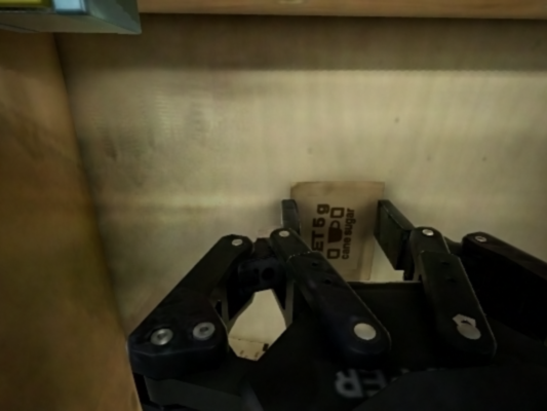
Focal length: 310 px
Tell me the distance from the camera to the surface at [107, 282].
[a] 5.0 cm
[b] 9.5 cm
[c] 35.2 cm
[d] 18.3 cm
[d] 18.3 cm
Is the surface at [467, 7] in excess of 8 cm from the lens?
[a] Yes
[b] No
[a] Yes
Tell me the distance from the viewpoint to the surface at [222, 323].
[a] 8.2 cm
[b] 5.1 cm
[a] 8.2 cm
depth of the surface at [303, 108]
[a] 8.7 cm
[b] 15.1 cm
[b] 15.1 cm
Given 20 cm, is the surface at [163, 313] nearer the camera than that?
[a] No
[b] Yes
[b] Yes
